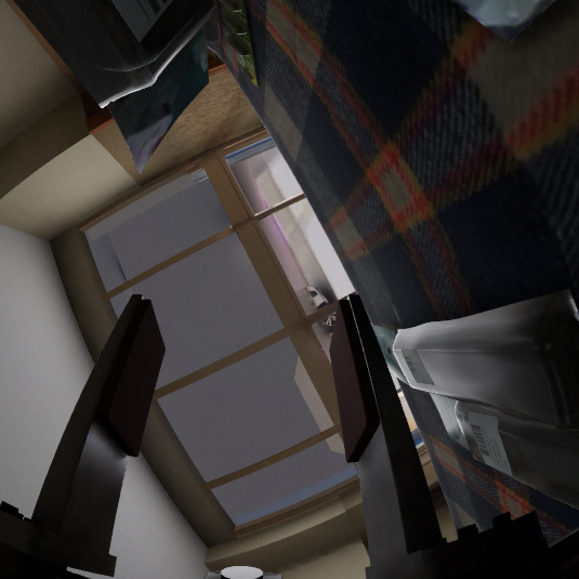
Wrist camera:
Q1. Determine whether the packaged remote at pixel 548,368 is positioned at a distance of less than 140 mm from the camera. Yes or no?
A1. yes

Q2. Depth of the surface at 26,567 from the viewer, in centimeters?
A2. Maybe 2.7 cm.

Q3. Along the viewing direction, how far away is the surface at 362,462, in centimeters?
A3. The depth is 7.4 cm.

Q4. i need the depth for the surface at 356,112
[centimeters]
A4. The depth is 16.4 cm.

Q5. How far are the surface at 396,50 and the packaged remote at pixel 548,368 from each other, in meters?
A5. Around 0.133 m.

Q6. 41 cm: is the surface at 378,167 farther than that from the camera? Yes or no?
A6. no

